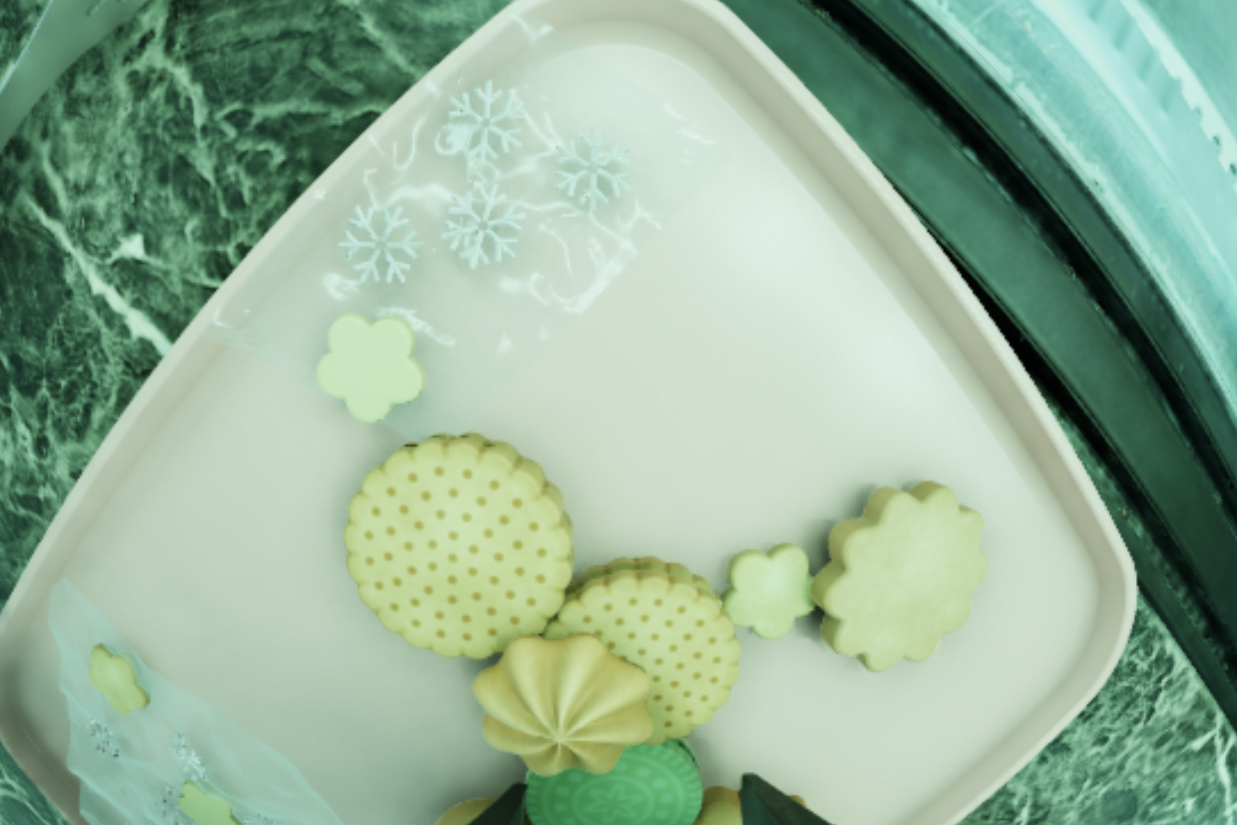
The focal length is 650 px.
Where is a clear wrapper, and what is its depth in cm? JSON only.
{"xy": [392, 219], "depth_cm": 11.2}
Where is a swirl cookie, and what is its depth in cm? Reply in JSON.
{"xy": [597, 691], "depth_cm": 11.0}
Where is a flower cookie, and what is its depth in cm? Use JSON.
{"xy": [903, 591], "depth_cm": 12.0}
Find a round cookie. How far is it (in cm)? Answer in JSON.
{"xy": [456, 545], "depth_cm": 11.8}
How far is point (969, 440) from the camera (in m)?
0.130
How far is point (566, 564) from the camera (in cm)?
11.9
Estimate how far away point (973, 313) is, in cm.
11.8
